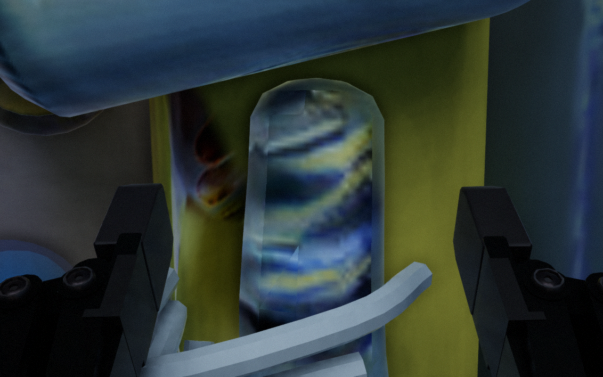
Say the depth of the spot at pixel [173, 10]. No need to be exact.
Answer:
11 cm
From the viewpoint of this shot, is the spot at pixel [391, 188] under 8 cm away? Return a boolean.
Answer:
false
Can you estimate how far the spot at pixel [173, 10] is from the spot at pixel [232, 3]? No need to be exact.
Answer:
1 cm
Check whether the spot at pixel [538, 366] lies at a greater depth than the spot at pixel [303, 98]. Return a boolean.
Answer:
false
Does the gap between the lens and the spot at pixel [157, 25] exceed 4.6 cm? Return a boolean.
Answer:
true
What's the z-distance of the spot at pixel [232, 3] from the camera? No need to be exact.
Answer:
11 cm
